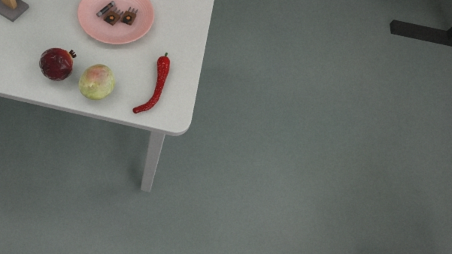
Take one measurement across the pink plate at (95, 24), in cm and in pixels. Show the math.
Real size: about 19.3 cm
Opposite edges: (77, 14), (153, 14)
Size in the image = 153 - 77 = 76 px
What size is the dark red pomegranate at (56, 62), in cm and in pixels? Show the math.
Real size: about 7.4 cm
Opposite edges: (54, 81), (59, 48)
Size in the image = sqrt((59 - 54)^2 + (81 - 48)^2) = 33 px
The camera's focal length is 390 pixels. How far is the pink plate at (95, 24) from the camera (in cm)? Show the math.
Distance = focal length * real size / size in the image = 390 * 19.3 / 76 = 99.0 cm
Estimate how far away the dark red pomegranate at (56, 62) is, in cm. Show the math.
Distance = focal length * real size / size in the image = 390 * 7.4 / 33 = 87.5 cm
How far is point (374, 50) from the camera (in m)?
2.016
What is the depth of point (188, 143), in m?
1.662
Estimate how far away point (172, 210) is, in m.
1.522
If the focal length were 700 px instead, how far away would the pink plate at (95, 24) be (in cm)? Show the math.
Distance = focal length * real size / size in the image = 700 * 19.3 / 76 = 177.8 cm
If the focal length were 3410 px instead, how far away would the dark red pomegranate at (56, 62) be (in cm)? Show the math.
Distance = focal length * real size / size in the image = 3410 * 7.4 / 33 = 764.7 cm
